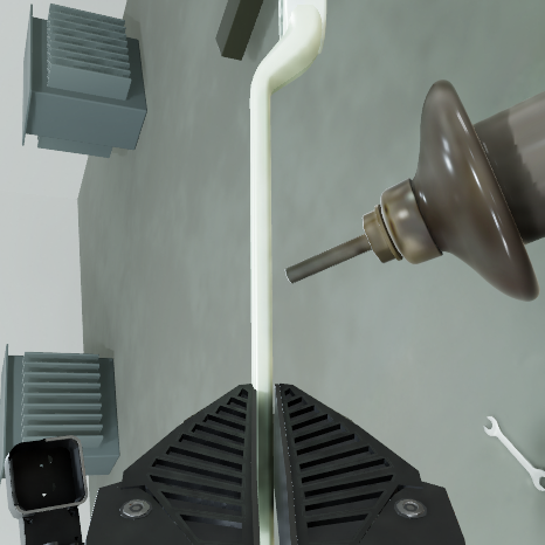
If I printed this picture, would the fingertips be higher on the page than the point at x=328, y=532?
yes
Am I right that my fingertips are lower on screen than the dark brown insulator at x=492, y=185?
yes
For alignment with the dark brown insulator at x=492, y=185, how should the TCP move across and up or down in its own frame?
right: 11.2 cm, up: 3.3 cm
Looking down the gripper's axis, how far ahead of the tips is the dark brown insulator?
17.1 cm
